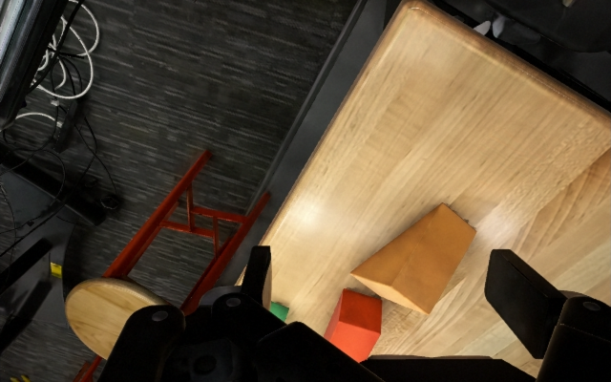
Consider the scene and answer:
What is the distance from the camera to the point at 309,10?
113.0 cm

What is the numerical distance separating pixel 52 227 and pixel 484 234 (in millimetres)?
1735

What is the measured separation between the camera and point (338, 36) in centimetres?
115.0

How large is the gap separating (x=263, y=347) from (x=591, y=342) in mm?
73

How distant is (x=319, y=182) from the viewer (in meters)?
0.299

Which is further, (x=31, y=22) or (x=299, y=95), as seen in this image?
(x=299, y=95)

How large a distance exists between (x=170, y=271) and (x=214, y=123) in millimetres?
820

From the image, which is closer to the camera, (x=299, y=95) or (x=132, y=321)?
(x=132, y=321)

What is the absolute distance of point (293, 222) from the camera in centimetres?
32.3

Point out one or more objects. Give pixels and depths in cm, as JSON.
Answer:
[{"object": "triangular block", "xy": [414, 265], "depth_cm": 27.6}, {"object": "stool", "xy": [90, 317], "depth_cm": 98.8}]

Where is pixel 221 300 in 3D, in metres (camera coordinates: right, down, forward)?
(-0.023, 0.030, 0.108)

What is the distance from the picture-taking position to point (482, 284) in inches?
12.59

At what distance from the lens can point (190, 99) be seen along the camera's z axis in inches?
53.11

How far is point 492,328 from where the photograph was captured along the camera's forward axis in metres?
0.343

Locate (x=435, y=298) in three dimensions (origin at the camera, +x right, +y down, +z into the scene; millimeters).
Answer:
(93, 77, 280)

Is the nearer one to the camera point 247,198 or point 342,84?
point 342,84

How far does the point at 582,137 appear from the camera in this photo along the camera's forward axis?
246mm

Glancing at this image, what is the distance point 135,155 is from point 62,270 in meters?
0.667
